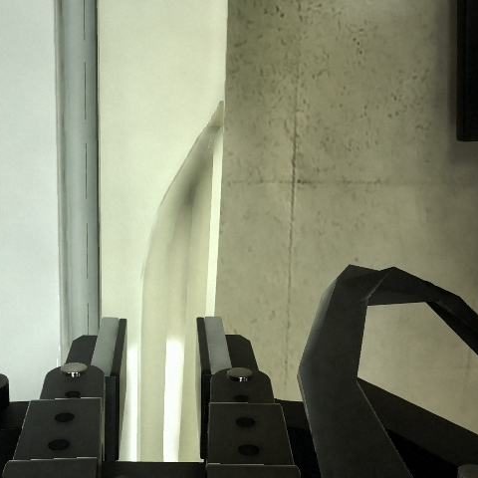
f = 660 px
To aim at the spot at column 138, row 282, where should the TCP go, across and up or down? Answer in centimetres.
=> 0.7 cm left and 1.3 cm up
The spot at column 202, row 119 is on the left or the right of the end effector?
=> right
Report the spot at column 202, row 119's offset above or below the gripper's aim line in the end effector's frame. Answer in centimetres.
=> 6.2 cm up
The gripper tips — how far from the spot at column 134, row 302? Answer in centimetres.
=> ~2.7 cm
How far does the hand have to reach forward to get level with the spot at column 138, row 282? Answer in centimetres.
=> ~2.6 cm
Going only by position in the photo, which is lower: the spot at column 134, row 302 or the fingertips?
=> the fingertips
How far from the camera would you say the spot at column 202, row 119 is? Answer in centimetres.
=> ~19.5 cm
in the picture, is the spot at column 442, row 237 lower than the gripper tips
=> no
